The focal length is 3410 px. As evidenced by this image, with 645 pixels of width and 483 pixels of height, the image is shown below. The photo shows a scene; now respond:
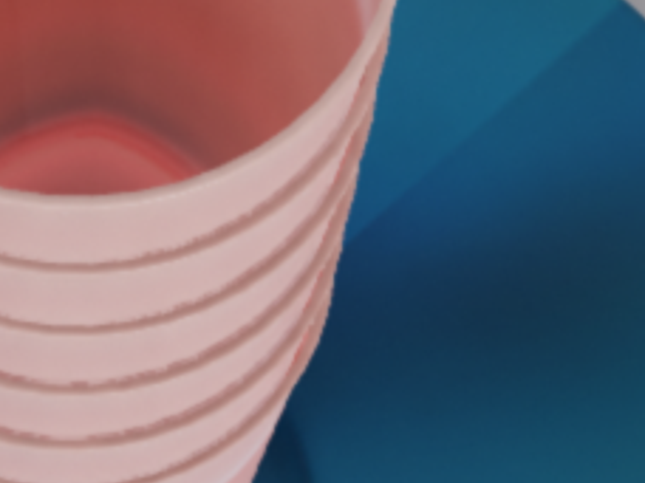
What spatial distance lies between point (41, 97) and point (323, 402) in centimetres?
13.2

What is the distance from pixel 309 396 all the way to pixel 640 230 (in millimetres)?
76

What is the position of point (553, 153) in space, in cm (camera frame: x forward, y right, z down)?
(67.3, 4.5, -1.7)

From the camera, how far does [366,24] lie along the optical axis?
17.46 inches

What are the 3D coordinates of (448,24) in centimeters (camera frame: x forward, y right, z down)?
(68.3, 2.5, -4.4)

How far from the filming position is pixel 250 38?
49.4 centimetres

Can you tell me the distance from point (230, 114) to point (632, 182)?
17.4 cm

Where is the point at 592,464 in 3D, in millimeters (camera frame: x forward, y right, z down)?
(647, 51, 42)

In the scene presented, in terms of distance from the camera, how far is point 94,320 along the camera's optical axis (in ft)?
1.436

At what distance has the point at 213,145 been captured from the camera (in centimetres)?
52.8

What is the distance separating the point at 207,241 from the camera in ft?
1.380

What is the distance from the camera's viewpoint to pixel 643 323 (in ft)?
2.166

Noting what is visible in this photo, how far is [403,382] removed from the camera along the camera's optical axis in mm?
648

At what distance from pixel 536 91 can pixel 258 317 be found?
22.0cm

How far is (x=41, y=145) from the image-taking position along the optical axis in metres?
0.539

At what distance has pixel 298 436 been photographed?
64.1cm
